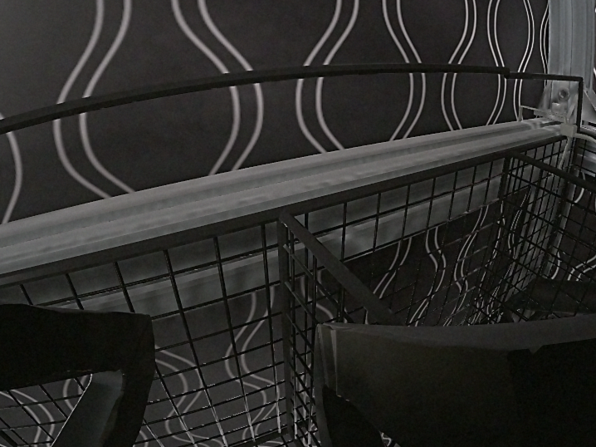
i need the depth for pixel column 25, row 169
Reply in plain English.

8.4 centimetres from the camera.

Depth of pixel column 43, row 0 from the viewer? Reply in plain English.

6.6 centimetres.

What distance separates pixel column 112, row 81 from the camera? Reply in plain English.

Maybe 8.8 centimetres.

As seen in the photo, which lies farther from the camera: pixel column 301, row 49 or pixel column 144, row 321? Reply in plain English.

I'd go with pixel column 301, row 49.

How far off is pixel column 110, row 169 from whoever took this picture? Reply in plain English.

Somewhere near 9.9 centimetres.

